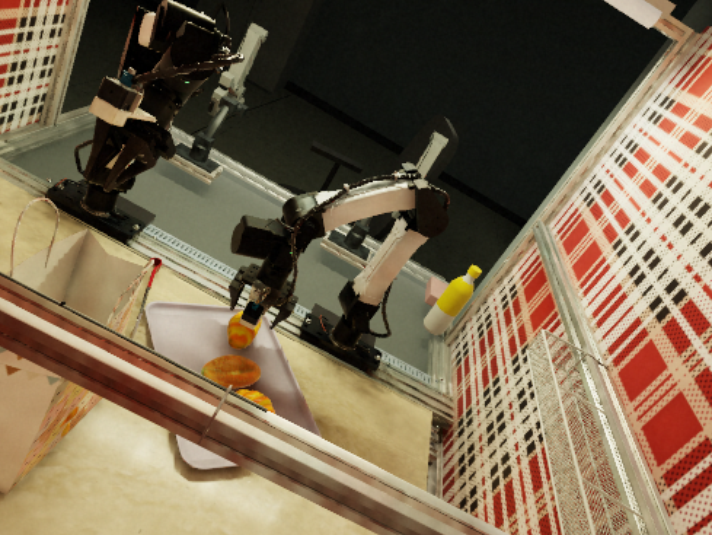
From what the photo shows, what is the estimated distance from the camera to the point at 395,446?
1.125 metres

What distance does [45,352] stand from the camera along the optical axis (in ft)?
1.231

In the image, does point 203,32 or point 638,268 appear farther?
point 638,268

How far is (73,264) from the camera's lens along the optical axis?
796mm

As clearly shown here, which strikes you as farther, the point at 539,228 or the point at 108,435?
the point at 539,228

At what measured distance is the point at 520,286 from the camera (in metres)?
1.326

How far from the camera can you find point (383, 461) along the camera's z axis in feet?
3.532

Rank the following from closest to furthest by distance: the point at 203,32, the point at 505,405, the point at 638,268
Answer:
the point at 203,32
the point at 638,268
the point at 505,405

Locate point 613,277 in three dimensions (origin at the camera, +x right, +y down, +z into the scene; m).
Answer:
(0.446, 0.018, 0.964)

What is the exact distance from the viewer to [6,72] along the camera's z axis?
4.029ft

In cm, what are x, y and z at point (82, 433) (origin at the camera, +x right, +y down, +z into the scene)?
(-40.3, 24.4, 82.4)

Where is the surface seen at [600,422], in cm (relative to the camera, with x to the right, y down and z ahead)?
(32.7, 20.6, 74.3)

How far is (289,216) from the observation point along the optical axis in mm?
1010

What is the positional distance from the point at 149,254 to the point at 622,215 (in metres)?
0.980

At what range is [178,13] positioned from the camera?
755 millimetres

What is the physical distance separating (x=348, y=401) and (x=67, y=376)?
2.742 feet

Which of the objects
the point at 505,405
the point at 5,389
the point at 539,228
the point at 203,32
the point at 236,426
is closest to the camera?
the point at 236,426

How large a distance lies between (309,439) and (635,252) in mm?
755

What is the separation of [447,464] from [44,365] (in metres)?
0.993

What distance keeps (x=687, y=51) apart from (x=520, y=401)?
31.34 inches

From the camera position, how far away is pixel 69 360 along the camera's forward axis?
0.377 metres

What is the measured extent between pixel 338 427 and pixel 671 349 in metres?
0.609

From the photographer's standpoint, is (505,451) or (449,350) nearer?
(505,451)
